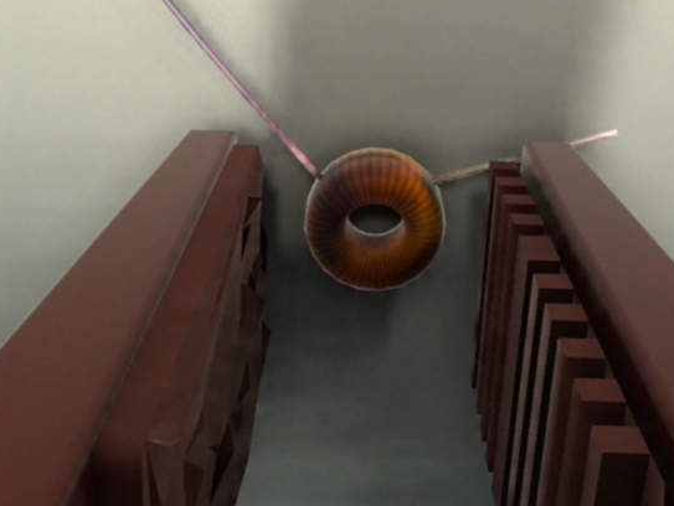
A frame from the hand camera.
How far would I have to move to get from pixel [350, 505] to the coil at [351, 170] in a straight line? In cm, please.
approximately 4.5 centimetres

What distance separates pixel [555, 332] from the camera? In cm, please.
approximately 5.0 centimetres

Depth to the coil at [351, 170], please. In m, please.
approximately 0.080 metres

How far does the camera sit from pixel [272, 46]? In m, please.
approximately 0.081 metres

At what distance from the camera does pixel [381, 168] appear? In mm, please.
approximately 80 millimetres

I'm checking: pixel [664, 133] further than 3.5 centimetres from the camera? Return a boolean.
true

